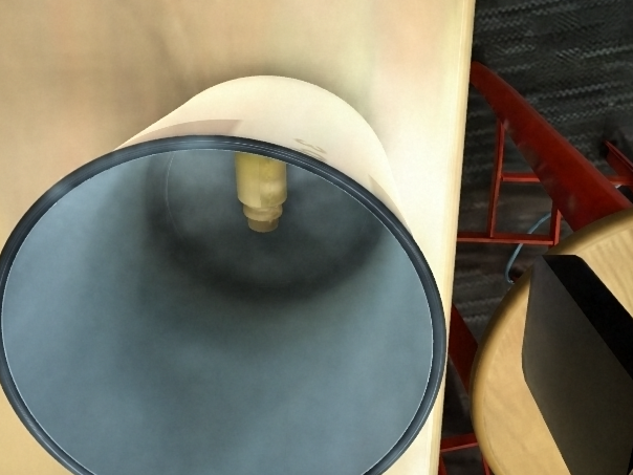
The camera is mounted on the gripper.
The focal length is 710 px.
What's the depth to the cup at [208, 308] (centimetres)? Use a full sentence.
The cup at [208, 308] appears at a camera distance of 19.5 centimetres.
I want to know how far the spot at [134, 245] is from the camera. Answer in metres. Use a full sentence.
The range from the camera to the spot at [134, 245] is 0.183 metres.
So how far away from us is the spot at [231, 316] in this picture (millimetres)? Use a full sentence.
Seen from the camera, the spot at [231, 316] lies at a depth of 197 millimetres.
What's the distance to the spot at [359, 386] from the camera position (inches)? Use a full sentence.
In camera coordinates, the spot at [359, 386] has a depth of 5.8 inches.
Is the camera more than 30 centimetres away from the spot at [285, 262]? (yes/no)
No.
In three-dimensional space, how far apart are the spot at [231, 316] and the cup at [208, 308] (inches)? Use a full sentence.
A straight line from the spot at [231, 316] to the cup at [208, 308] would be 0.3 inches long.
